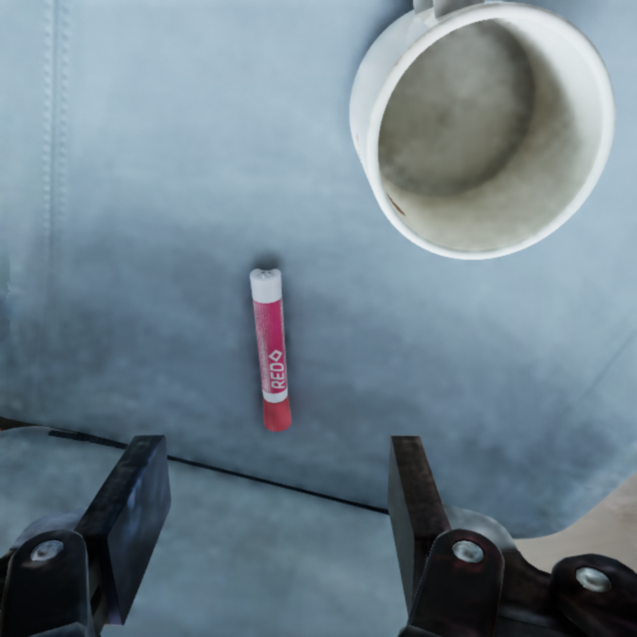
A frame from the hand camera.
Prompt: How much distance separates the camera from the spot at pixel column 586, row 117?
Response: roughly 20.3 centimeters

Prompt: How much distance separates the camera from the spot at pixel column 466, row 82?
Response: roughly 27.3 centimeters

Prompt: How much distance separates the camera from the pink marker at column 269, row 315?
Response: roughly 32.8 centimeters

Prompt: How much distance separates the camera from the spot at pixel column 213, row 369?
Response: roughly 36.8 centimeters

